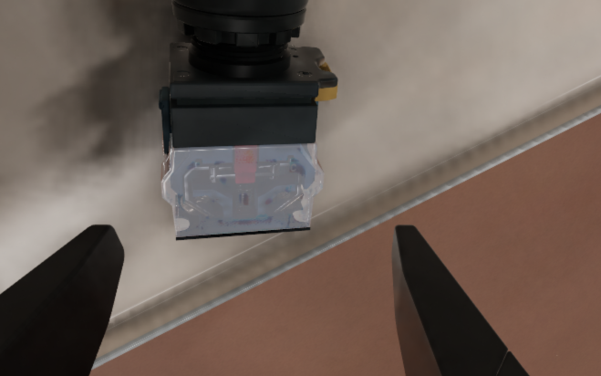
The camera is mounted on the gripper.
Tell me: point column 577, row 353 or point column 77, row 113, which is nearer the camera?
point column 77, row 113
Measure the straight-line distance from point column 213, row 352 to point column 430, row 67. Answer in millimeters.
291 mm
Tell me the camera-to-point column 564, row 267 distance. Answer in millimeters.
439 mm
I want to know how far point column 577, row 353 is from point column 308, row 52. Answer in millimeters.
479 mm
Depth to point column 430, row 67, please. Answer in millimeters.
156 mm
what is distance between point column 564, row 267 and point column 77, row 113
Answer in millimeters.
414 mm
